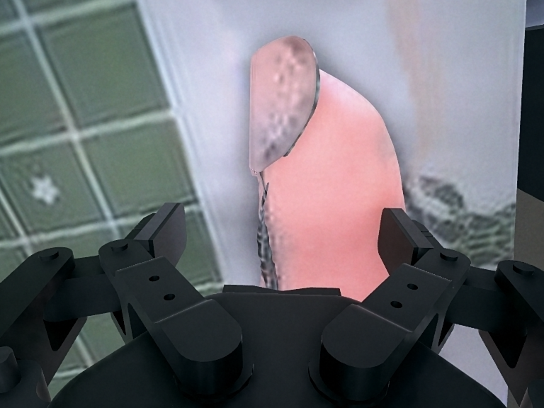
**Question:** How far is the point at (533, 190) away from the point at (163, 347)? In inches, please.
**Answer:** around 14.1 inches

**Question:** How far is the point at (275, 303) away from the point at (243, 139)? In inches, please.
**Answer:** around 3.8 inches

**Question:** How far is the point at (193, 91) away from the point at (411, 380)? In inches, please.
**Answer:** around 5.4 inches

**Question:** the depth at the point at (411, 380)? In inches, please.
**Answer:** around 2.5 inches

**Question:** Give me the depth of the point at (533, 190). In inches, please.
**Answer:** around 12.3 inches

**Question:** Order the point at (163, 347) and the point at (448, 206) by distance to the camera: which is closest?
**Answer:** the point at (163, 347)

